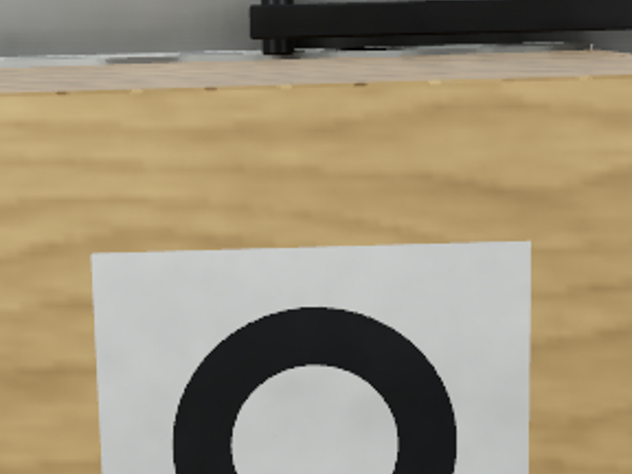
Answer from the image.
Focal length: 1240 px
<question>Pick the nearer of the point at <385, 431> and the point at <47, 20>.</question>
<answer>The point at <385, 431>, by the look of it.</answer>
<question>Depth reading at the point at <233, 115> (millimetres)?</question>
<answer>It's 99 millimeters away.</answer>
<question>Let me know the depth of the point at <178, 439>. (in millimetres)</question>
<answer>It's about 104 millimeters away.</answer>
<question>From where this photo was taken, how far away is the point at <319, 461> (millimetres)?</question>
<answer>105 millimeters.</answer>
